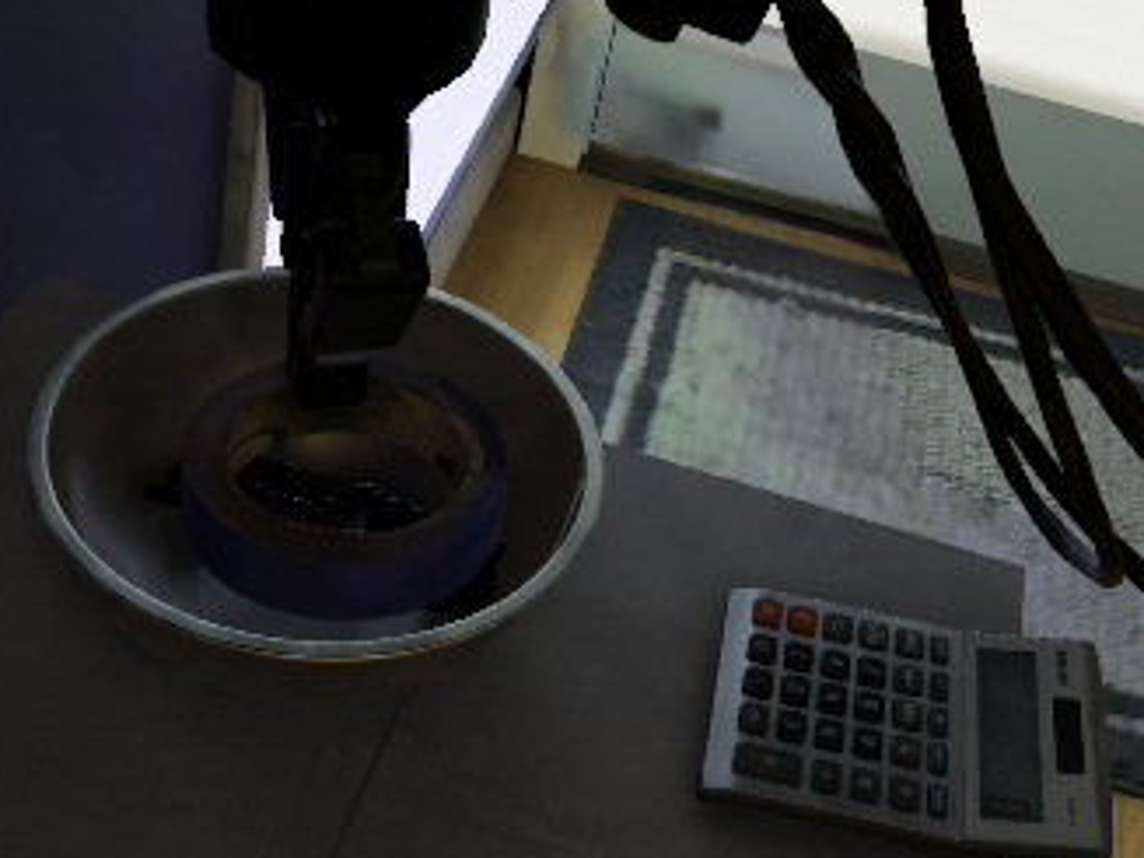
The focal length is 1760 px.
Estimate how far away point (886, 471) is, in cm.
195.0
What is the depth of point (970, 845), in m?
0.607
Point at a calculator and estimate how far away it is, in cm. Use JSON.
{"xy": [872, 702], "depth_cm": 64.9}
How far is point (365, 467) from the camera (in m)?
0.702
